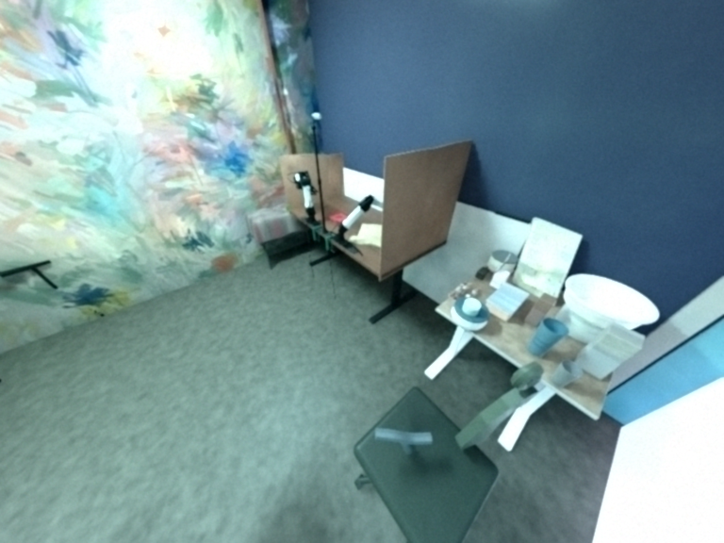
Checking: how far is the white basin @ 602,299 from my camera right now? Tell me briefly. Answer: Roughly 1.166 metres.
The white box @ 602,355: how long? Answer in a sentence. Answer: I'd put the white box @ 602,355 at 0.254 metres.
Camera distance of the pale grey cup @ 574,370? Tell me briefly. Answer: Roughly 0.921 metres.
